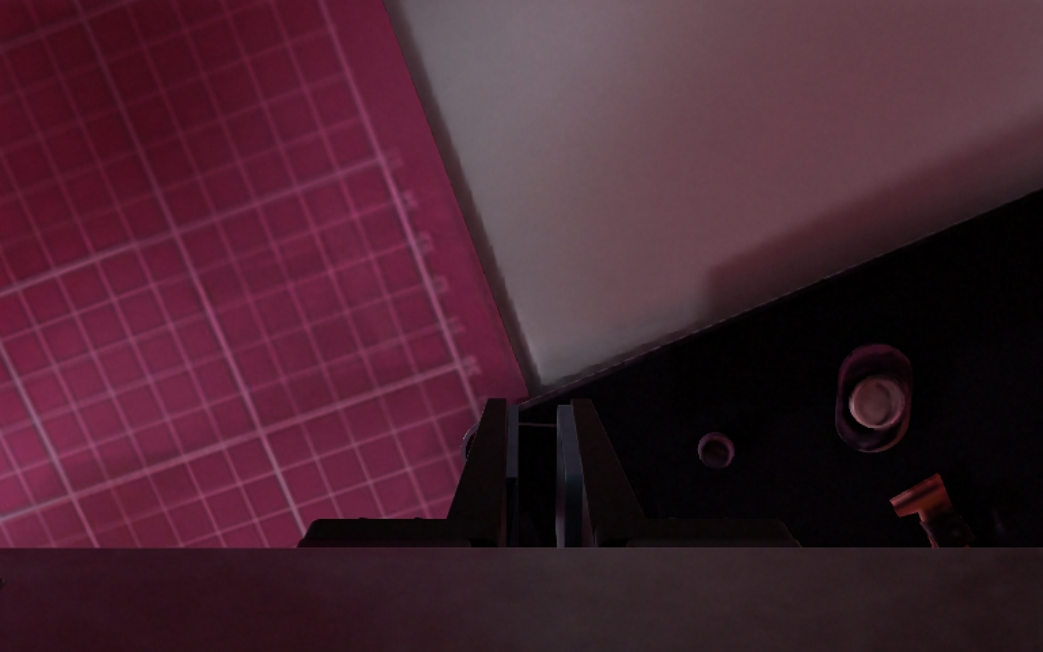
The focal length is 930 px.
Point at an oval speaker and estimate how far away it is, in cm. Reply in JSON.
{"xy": [867, 368], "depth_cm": 21.0}
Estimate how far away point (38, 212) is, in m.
0.21
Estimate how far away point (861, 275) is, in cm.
21.0
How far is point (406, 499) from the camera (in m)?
0.23
